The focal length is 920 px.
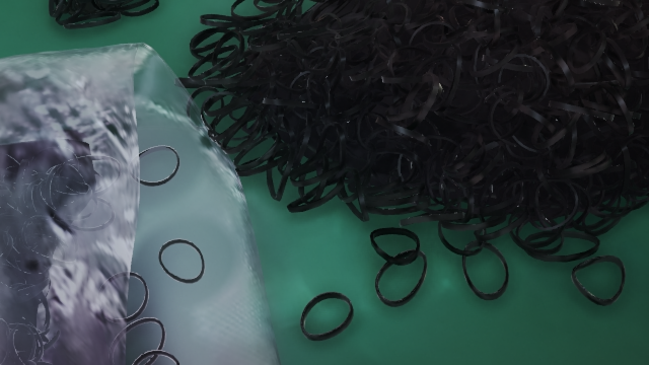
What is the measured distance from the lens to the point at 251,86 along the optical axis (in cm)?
53.7

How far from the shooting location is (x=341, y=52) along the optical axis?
1.679 feet

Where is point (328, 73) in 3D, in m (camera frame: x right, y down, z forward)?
(0.002, -0.061, 0.518)

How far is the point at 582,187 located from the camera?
1.539 ft

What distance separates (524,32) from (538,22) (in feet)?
0.058

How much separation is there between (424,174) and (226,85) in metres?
0.128

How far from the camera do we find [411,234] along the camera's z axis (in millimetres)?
479

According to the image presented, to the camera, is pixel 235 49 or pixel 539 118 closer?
pixel 539 118

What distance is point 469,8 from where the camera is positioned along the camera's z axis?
0.510m

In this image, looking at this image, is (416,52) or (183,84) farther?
(183,84)

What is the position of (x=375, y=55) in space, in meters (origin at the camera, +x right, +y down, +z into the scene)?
(0.028, -0.070, 0.507)

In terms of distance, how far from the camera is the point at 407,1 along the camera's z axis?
53.0cm

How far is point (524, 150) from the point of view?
0.482m

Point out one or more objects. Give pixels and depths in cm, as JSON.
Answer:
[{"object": "loose black band", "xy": [421, 254], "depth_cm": 47.6}, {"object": "black rubber ring", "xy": [185, 242], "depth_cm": 49.5}]

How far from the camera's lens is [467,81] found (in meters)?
0.494

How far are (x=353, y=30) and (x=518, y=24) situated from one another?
9.2cm

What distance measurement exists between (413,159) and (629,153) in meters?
0.115

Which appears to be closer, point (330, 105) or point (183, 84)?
point (330, 105)
